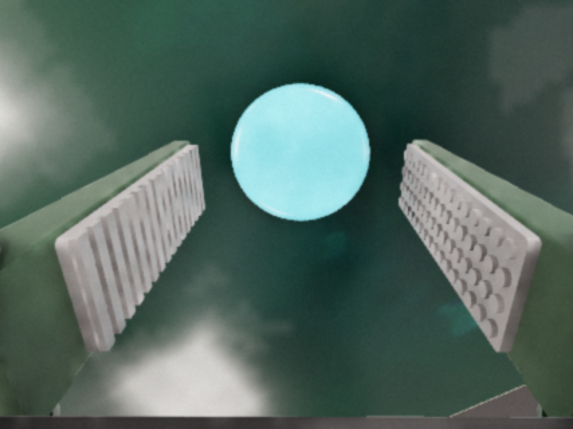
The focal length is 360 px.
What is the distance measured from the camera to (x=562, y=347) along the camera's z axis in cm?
4.7

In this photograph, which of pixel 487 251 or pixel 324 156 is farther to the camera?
pixel 324 156

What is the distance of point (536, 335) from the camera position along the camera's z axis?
52 mm

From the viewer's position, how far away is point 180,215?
0.324 ft

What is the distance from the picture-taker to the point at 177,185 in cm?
9.7

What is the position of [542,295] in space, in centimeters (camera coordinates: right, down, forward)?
(3.7, 1.2, 5.1)

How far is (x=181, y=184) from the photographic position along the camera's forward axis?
10.0 cm

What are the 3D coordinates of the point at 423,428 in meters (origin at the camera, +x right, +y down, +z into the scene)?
(0.009, 0.015, 0.024)

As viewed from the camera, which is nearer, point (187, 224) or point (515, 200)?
point (515, 200)

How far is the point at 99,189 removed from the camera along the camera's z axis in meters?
0.072

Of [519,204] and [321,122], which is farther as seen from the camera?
[321,122]

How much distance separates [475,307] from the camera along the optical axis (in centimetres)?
6.5

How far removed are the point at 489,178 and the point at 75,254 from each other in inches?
3.07

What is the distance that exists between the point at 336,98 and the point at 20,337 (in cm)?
11.0

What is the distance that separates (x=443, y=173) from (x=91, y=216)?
7.3 cm

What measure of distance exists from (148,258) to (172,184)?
2.2 centimetres

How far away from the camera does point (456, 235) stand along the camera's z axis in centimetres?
7.3
